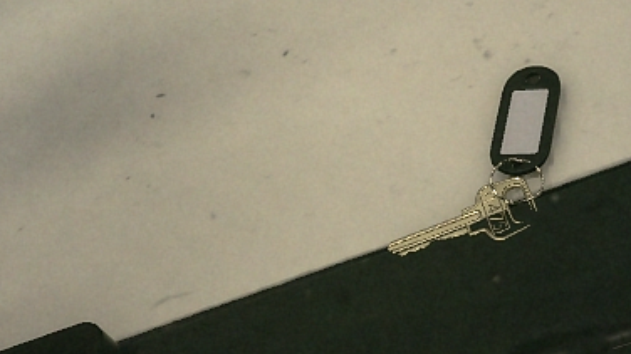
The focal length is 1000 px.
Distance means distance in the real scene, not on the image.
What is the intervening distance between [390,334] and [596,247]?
71mm

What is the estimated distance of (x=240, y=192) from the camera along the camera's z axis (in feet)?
1.282

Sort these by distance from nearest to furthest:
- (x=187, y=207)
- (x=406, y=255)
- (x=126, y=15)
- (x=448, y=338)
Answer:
(x=448, y=338), (x=406, y=255), (x=187, y=207), (x=126, y=15)

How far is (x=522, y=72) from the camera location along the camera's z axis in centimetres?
36.5

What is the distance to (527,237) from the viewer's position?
1.056ft

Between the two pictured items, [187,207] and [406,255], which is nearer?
[406,255]

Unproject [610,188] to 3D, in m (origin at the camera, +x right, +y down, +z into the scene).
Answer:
(0.096, 0.004, 0.321)

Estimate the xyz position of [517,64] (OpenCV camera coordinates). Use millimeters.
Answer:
(77, -43, 375)

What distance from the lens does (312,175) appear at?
1.251 ft

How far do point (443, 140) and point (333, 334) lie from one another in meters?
0.086

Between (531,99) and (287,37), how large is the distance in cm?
12.6

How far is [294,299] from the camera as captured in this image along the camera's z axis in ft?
1.128

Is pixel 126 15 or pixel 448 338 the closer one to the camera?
pixel 448 338

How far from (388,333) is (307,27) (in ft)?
0.545

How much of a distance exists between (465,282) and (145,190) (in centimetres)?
15.2

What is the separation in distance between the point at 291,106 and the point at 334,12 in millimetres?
54

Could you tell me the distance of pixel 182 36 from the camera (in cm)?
46.9

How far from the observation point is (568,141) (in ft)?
1.126

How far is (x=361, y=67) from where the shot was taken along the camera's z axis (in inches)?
16.06

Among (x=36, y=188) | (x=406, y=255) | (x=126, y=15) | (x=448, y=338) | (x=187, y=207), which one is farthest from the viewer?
(x=126, y=15)

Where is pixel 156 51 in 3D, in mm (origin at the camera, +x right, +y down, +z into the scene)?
(-73, -58, 469)

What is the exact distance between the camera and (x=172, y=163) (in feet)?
1.366
